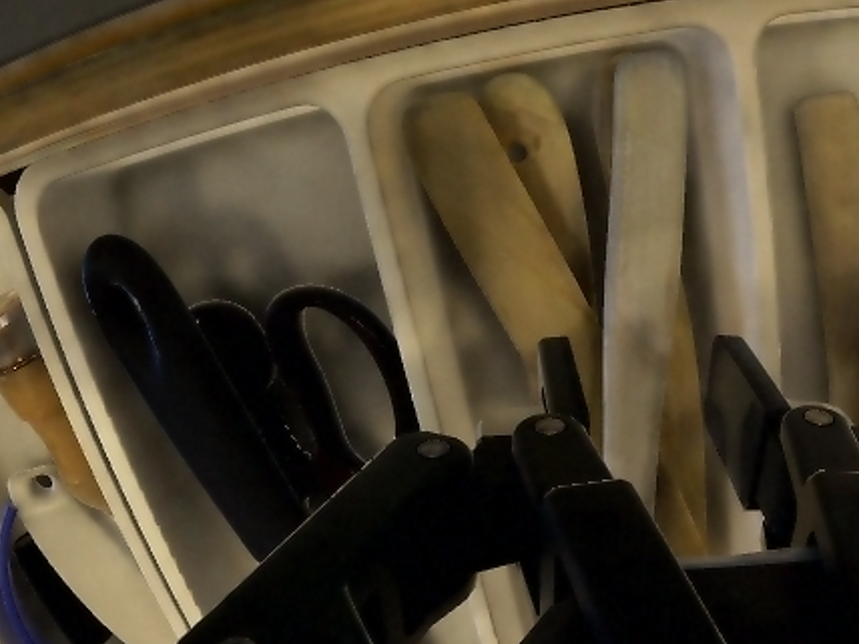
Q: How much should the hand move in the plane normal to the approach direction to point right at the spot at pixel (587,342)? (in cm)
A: left by 0.6 cm / down by 1.0 cm
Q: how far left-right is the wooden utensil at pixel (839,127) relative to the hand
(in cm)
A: right by 6.9 cm
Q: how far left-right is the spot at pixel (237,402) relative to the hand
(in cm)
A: left by 10.6 cm
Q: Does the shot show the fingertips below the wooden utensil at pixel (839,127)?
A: yes
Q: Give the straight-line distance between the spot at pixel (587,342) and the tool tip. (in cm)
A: 4.4 cm
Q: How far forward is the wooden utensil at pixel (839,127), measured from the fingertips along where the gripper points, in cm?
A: 6.2 cm
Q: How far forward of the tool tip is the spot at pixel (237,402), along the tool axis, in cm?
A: 4.2 cm
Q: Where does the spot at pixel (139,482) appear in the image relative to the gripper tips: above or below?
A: below
